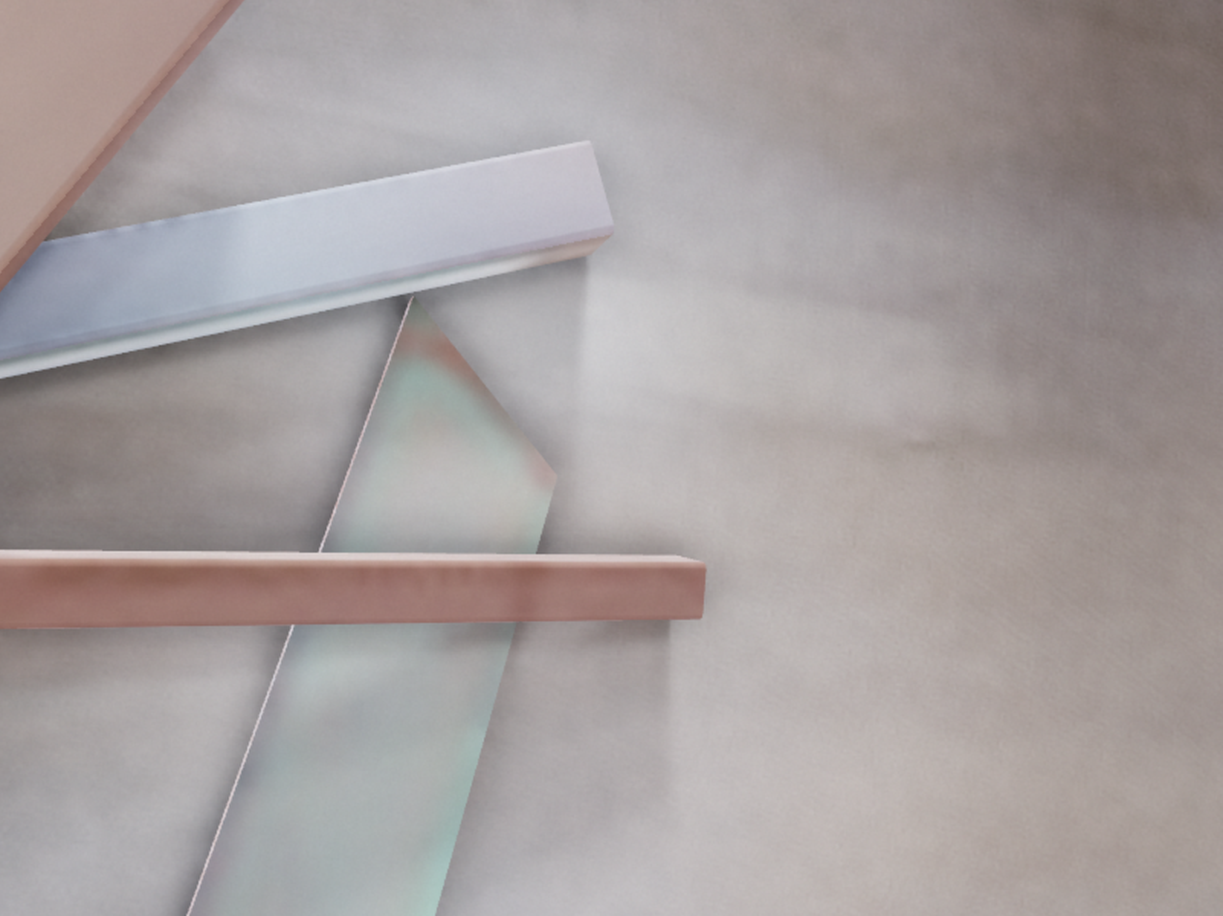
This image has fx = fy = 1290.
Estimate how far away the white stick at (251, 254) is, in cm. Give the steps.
Physical size ≈ 2.5 cm
Endpoints: (241, 204), (266, 322)
Size in the image = √((266 − 241)² + (322 − 204)²) = 121 px
Depth = focal length × physical size / size in the image = 1290 × 2.5 / 121 = 26.7 cm
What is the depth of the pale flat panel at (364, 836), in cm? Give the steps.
Physical size ≈ 4.8 cm
Endpoints: (229, 799), (450, 860)
Size in the image = √((450 − 229)² + (860 − 799)²) = 229 px
Depth = focal length × physical size / size in the image = 1290 × 4.8 / 229 = 27.0 cm
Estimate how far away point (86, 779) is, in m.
0.261
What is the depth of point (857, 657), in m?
0.302
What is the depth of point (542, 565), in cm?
26.4
